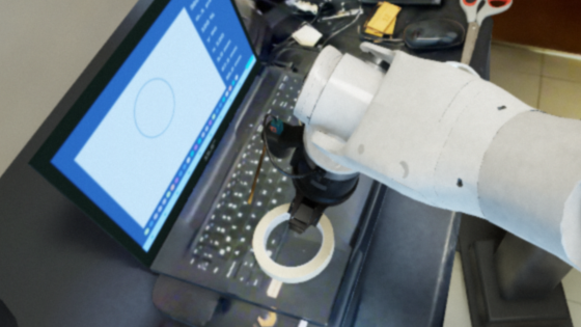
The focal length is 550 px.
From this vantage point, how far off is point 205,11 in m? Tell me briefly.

0.747 m or so.

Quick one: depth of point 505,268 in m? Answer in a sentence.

The camera is 1.260 m from point 505,268.

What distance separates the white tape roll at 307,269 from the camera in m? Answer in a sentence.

It's about 0.697 m away.

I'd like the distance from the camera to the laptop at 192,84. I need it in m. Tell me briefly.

Approximately 0.752 m.

